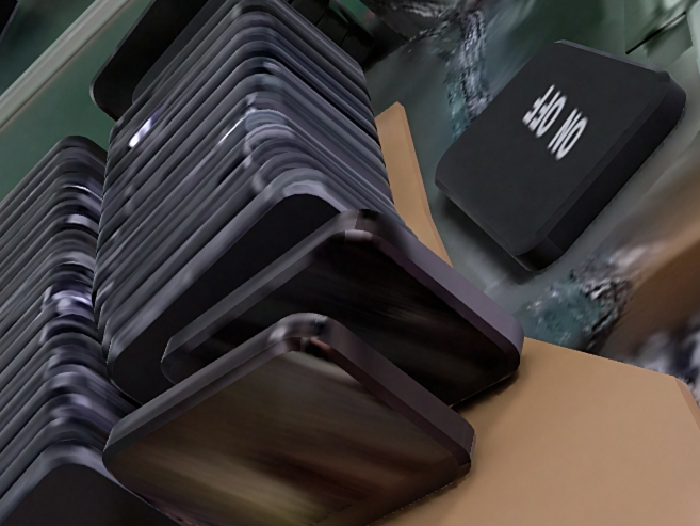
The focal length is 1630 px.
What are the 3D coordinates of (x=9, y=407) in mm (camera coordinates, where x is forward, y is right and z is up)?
(507, -104, -44)

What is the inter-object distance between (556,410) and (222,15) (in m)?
0.261

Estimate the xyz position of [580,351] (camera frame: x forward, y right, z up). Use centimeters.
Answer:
(39.4, 5.6, -2.2)

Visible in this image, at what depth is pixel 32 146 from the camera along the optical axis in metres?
1.108

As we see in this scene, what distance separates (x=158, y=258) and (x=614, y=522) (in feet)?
0.610

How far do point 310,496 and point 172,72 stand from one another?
0.233 m

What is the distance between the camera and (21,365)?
52.5cm

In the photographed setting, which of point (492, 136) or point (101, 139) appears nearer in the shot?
point (492, 136)

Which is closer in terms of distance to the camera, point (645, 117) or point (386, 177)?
point (645, 117)

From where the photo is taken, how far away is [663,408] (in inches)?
13.94

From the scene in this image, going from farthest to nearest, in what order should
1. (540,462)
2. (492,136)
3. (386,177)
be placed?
(386,177) > (492,136) > (540,462)

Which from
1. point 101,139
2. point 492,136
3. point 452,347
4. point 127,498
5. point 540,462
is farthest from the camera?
point 101,139

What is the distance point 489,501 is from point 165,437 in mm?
85

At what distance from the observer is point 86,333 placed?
523mm

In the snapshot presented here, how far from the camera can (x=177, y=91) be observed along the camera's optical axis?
22.78 inches

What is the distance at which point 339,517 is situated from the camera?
1.383 ft

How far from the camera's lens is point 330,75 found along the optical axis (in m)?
0.578

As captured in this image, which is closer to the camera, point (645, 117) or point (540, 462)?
point (540, 462)

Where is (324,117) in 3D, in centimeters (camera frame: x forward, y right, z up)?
(53.0, -0.8, 4.7)

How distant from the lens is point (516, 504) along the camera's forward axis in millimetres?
376

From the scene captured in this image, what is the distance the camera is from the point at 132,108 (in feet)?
2.015

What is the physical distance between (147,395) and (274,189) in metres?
0.075

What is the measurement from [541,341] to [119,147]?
0.233 m
